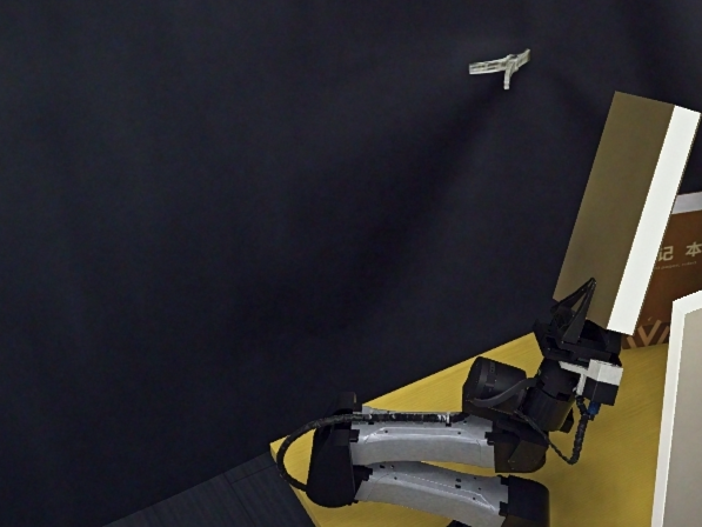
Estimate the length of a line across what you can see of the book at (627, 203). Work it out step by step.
Real span ≈ 26.5 cm
Edges: (591, 320), (659, 101)
Apparent span = √((659 − 591)² + (320 − 101)²) = 229 px
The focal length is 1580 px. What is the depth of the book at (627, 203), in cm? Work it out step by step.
Depth = focal length × real span ÷ apparent span = 1580 × 26.5 ÷ 229 = 182.8 cm
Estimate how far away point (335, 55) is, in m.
2.708
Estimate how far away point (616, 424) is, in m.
2.343
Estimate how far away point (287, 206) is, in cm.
290.8
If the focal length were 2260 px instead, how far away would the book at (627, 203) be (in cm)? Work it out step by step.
Depth = focal length × real span ÷ apparent span = 2260 × 26.5 ÷ 229 = 261.5 cm
